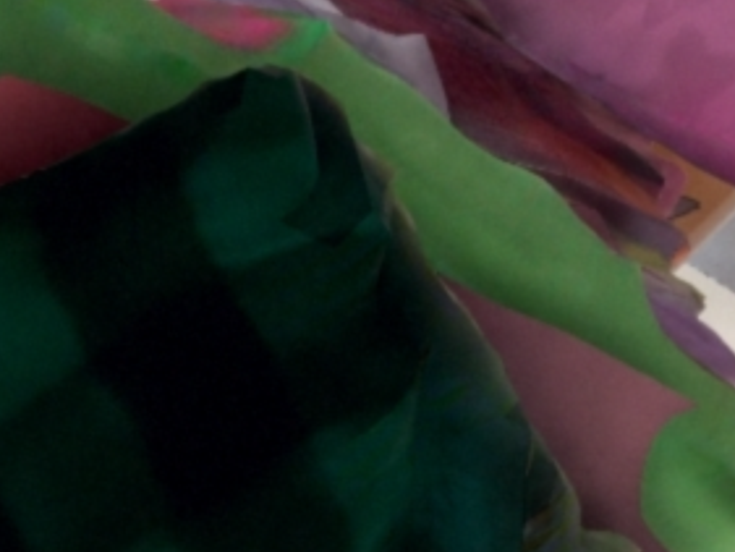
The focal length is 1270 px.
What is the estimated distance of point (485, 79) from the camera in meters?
0.371

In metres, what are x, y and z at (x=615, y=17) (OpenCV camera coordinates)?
(0.051, -0.054, 0.269)

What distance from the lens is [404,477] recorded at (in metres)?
0.206

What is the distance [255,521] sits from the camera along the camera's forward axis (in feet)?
0.632

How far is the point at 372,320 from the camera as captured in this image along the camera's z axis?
7.79 inches

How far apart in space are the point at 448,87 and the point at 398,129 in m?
0.121

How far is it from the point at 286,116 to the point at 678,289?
0.185 meters

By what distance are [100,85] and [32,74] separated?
12mm

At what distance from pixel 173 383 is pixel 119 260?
0.064 ft

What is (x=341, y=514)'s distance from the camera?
19.2cm

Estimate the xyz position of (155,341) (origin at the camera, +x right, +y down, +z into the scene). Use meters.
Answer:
(-0.030, 0.009, 0.180)

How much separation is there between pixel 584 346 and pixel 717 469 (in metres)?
0.032

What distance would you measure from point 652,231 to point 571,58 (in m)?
0.087

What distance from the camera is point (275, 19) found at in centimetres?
23.4

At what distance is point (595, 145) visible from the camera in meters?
0.378

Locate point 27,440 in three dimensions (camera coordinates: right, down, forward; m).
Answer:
(-0.053, 0.026, 0.194)

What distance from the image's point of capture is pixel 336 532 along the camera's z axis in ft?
0.630

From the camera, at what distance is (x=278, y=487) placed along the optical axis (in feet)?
0.628
